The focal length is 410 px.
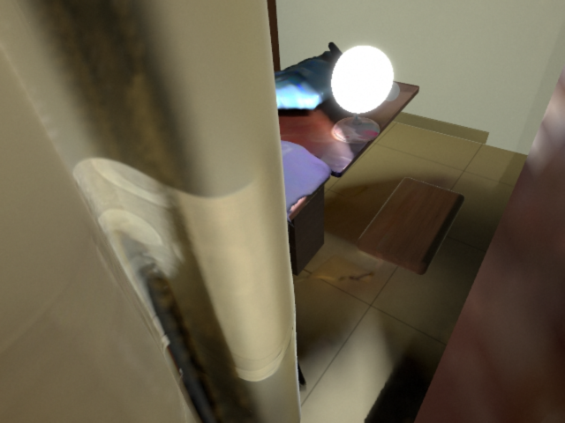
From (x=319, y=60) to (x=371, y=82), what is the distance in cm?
44.3

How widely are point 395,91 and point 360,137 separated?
0.146 metres

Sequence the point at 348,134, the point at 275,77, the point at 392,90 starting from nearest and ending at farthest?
the point at 392,90
the point at 348,134
the point at 275,77

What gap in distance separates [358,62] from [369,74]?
30 millimetres

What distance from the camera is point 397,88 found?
0.814m

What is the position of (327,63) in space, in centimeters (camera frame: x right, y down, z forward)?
(12.0, -39.8, 109.7)

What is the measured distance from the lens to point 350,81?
0.729 meters

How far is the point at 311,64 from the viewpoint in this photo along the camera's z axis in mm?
1090

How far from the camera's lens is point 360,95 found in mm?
728

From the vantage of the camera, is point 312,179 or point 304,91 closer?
point 312,179

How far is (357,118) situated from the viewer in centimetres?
94.8

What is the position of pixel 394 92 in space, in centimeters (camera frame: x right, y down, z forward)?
(22.1, -23.7, 80.7)

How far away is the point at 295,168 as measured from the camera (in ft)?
2.753

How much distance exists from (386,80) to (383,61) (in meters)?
0.033

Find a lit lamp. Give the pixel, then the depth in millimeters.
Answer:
(353, 89), 730 millimeters

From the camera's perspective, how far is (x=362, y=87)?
71.9 cm

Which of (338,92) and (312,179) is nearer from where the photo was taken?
(338,92)

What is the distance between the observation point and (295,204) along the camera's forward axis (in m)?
0.778
